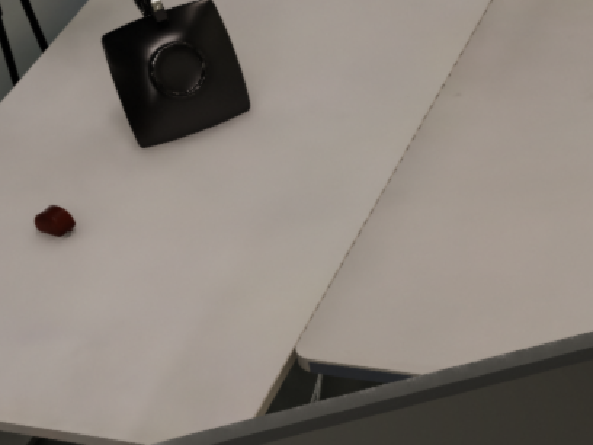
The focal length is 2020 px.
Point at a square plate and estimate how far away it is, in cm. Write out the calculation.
Pixel: (151, 61)
Opposite edges: (117, 92), (235, 53)
Span in the image = sqrt((235 - 117)^2 + (92 - 53)^2) = 124 px
Actual span ≈ 21.3 cm
Depth = focal length * actual span / span in the image = 2020 * 21.3 / 124 = 347.0 cm
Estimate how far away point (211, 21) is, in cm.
344.5
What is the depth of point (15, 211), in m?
3.339
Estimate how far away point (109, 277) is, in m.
3.118
